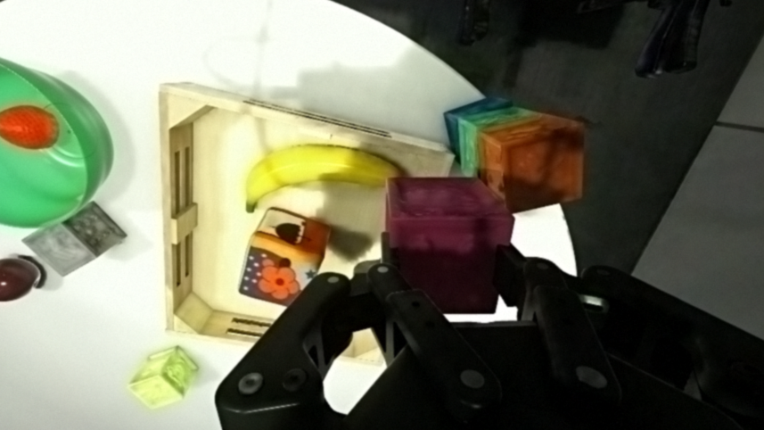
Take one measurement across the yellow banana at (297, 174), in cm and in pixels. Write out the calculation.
True span ≈ 14.9 cm
Opposite edges: (246, 185), (380, 158)
Apparent span = √((380 − 246)² + (185 − 158)²) = 137 px
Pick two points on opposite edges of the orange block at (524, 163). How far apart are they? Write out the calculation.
True span ≈ 7.5 cm
Opposite edges: (480, 174), (583, 150)
Apparent span = √((583 − 480)² + (174 − 150)²) = 106 px
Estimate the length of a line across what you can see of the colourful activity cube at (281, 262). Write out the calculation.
True span ≈ 10.6 cm
Opposite edges: (267, 301), (299, 214)
Apparent span = √((299 − 267)² + (301 − 214)²) = 93 px
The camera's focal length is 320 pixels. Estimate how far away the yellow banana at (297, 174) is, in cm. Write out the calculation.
Depth = focal length × true span / apparent span = 320 × 14.9 / 137 = 34.8 cm
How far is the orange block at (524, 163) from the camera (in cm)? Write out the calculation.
Depth = focal length × true span / apparent span = 320 × 7.5 / 106 = 22.6 cm
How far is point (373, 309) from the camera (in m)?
0.120
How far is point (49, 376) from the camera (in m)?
0.506
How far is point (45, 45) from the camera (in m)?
0.318
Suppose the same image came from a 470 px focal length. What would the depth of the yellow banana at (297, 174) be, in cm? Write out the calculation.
Depth = focal length × true span / apparent span = 470 × 14.9 / 137 = 51.1 cm
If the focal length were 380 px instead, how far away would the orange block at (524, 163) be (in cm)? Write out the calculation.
Depth = focal length × true span / apparent span = 380 × 7.5 / 106 = 26.9 cm
